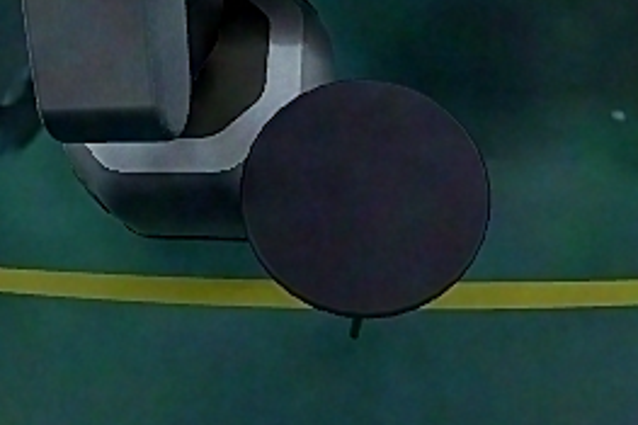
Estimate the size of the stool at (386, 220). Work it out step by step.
Physical size ≈ 31.2 cm
Opposite edges: (277, 111), (452, 286)
Apparent size = sqrt((452 - 277)^2 + (286 - 111)^2) = 247 px
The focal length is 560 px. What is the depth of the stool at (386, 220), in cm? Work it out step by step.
Depth = focal length * physical size / apparent size = 560 * 31.2 / 247 = 70.7 cm
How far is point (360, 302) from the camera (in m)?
0.651
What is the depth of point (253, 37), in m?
0.945
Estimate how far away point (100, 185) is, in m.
0.925
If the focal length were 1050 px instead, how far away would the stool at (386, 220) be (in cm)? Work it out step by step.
Depth = focal length * physical size / apparent size = 1050 * 31.2 / 247 = 132.6 cm
